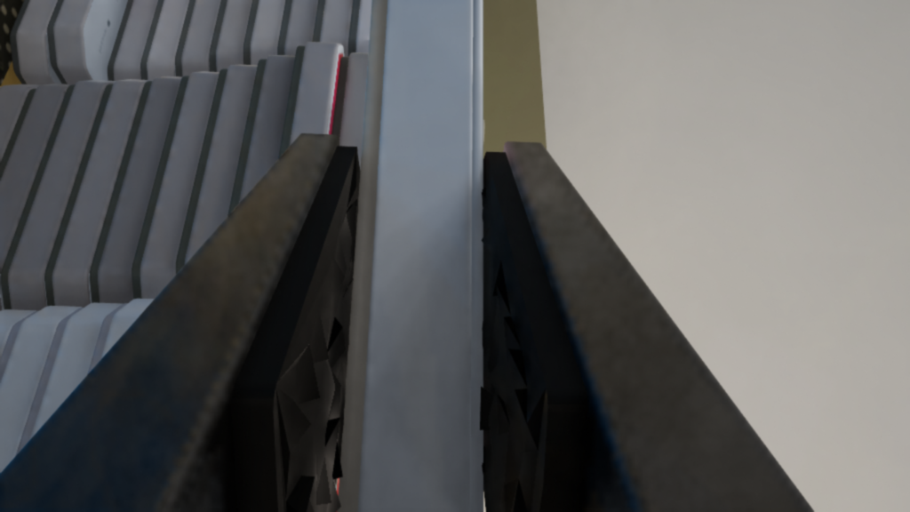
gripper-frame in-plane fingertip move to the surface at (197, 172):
Left by 7 cm / down by 3 cm
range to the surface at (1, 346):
19 cm
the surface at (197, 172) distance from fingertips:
15 cm
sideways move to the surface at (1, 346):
Left by 11 cm
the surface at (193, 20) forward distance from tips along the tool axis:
21 cm
